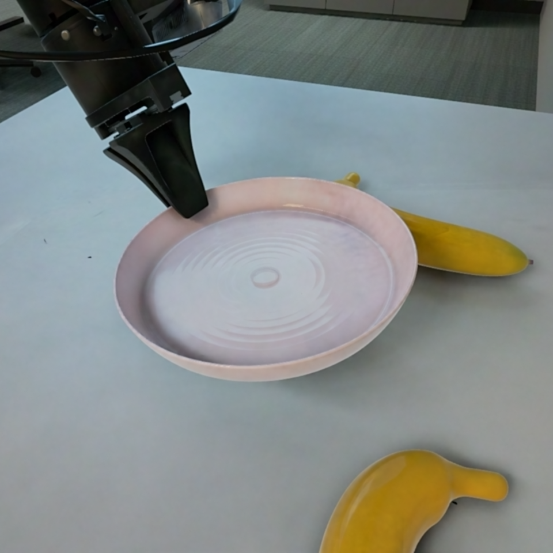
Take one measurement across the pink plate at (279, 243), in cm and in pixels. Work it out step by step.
True span ≈ 18.1 cm
Edges: (113, 279), (414, 279)
Apparent span = 414 − 113 = 301 px
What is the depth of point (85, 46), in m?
0.316
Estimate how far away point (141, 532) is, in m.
0.270
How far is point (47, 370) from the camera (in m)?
0.352
